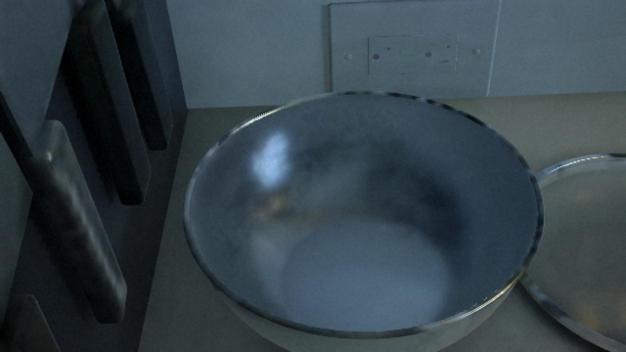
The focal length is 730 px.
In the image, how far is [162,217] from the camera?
1.597 feet

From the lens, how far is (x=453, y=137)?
0.461 meters

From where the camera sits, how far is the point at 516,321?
41.8cm

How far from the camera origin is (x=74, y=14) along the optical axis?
0.295 metres

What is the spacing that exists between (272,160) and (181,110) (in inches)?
4.80

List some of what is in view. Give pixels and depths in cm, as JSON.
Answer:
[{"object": "cleaver", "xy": [27, 32], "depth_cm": 24.7}, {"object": "steel bowl", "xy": [309, 227], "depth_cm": 47.9}, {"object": "kitchen knife", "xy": [94, 44], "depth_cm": 30.0}]

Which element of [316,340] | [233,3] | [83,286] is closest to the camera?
[83,286]

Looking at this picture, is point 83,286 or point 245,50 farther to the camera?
point 245,50

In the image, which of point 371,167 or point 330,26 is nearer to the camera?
point 371,167

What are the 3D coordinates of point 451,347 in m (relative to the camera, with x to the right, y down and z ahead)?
(0.077, 0.096, 0.407)

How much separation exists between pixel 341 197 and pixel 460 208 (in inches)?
3.11

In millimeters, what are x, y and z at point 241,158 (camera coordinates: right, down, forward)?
(-45, -11, 457)

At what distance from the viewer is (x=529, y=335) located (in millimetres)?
410

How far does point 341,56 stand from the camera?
549mm

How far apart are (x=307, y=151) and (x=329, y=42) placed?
10.2cm

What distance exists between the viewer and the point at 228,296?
13.74 inches

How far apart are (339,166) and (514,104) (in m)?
0.173

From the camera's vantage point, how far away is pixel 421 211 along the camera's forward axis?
477 millimetres
